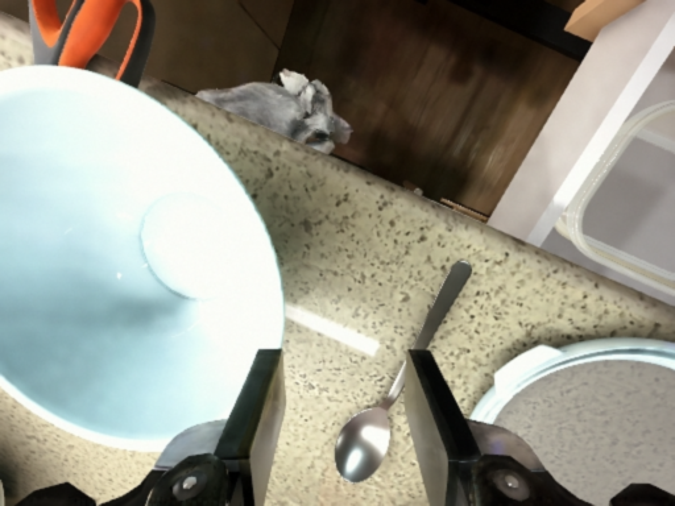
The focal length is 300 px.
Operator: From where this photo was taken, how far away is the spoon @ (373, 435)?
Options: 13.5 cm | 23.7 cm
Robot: 23.7 cm
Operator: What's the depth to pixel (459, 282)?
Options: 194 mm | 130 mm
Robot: 194 mm
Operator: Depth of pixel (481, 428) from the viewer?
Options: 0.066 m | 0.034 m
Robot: 0.066 m
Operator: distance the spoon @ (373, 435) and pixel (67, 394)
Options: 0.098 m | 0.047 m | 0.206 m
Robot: 0.206 m
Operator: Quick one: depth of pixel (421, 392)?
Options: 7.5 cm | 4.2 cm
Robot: 7.5 cm
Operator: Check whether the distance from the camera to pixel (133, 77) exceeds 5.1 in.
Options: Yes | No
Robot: Yes
